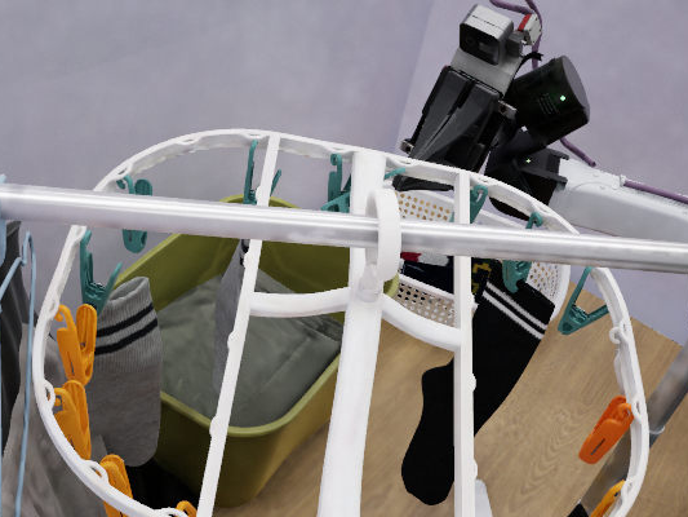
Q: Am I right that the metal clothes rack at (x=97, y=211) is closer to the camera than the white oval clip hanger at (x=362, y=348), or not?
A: yes
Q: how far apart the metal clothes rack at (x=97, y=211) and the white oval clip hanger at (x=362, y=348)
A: 7.1 inches
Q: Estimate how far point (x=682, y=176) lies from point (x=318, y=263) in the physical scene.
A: 23.1 inches
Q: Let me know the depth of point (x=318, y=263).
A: 44.9 inches
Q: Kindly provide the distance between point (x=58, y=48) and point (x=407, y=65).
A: 29.7 inches
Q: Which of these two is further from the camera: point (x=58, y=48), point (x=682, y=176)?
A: point (x=682, y=176)
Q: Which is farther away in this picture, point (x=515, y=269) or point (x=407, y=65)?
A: point (x=407, y=65)
